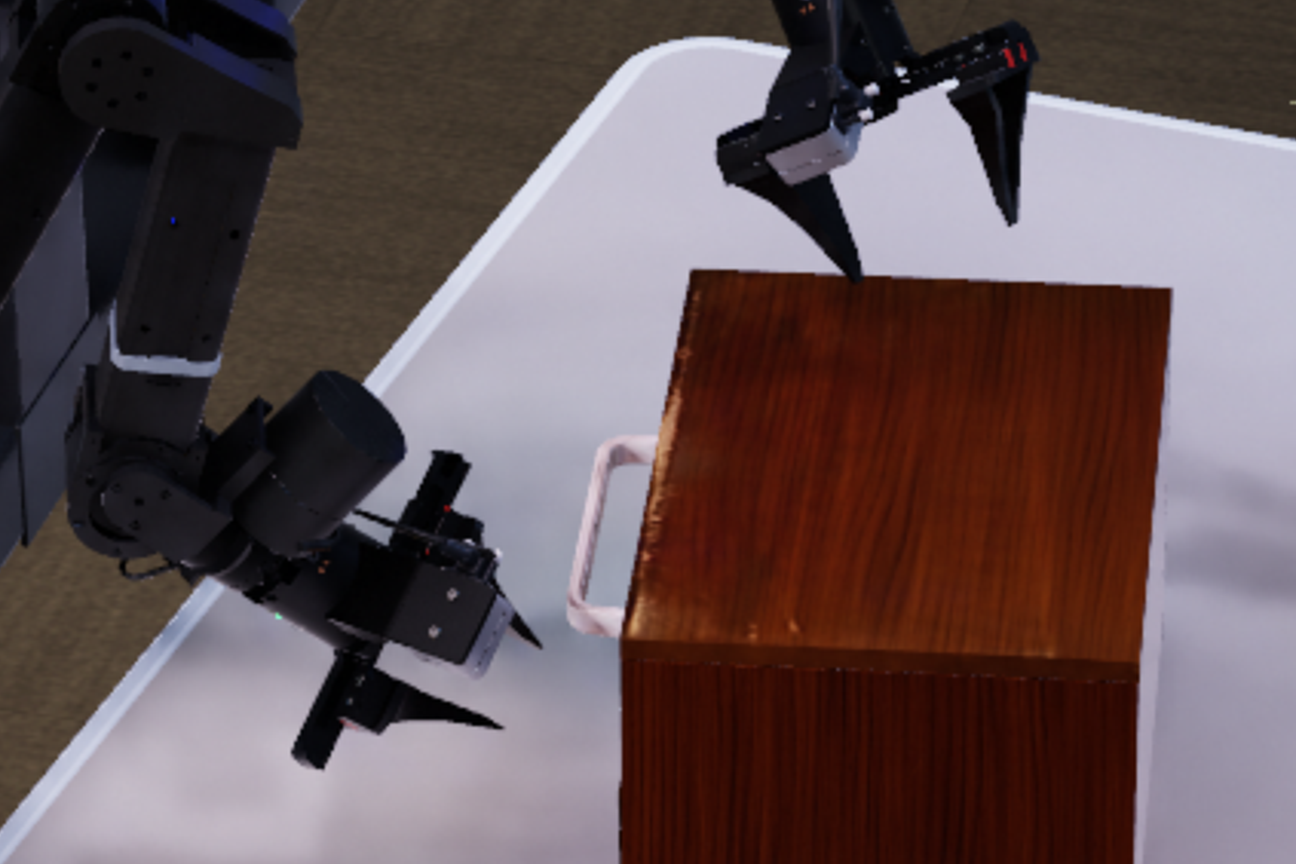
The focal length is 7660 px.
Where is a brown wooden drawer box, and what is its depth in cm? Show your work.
Pixel: (825, 519)
Opposite edges: (582, 632), (1160, 655)
Apparent span = sqrt((1160 - 582)^2 + (655 - 632)^2) = 578 px
Actual span: about 28.6 cm
Depth = focal length * actual span / apparent span = 7660 * 28.6 / 578 = 379.0 cm
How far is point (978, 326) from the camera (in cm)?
391.9
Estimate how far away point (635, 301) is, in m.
4.364
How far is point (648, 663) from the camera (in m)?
3.684
